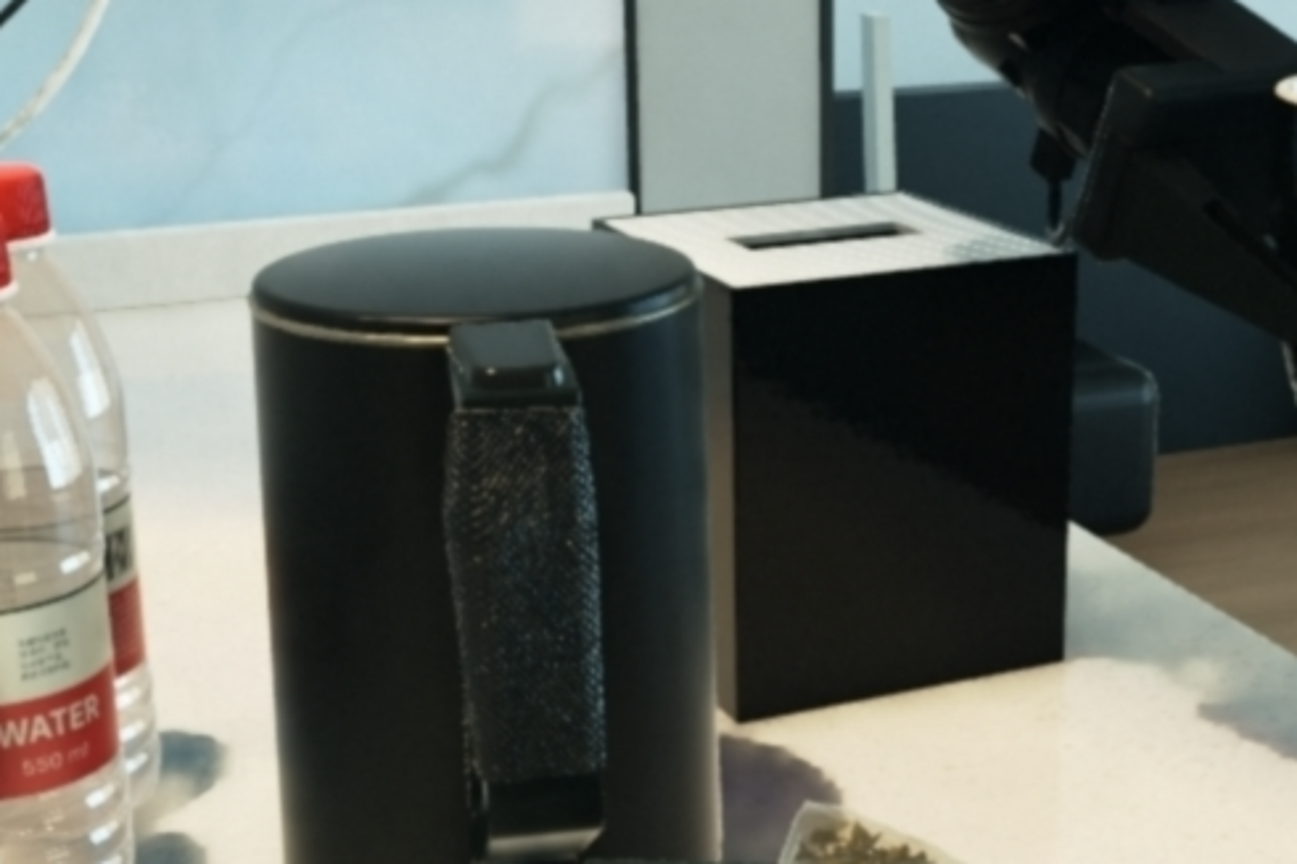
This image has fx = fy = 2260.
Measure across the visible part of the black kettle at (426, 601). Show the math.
Real size ≈ 12.1 cm
Endpoints: (267, 607), (712, 591)
Size in the image = sqrt((712 - 267)^2 + (607 - 591)^2) = 445 px
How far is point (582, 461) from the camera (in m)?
0.528
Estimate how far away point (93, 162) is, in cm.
134.1
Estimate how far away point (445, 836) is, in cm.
59.9
